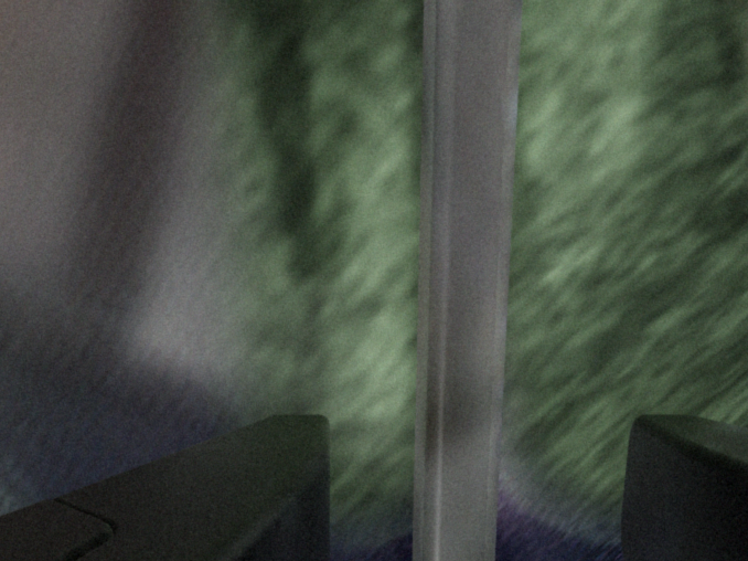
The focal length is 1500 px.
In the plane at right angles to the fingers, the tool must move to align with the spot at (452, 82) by 0.2 cm to the left and 2.5 cm up.
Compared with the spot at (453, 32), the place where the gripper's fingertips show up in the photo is lower.
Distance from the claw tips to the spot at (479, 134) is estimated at 2.3 cm.
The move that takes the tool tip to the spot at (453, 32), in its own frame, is 0.2 cm to the left, 2.9 cm up and 0.8 cm forward.
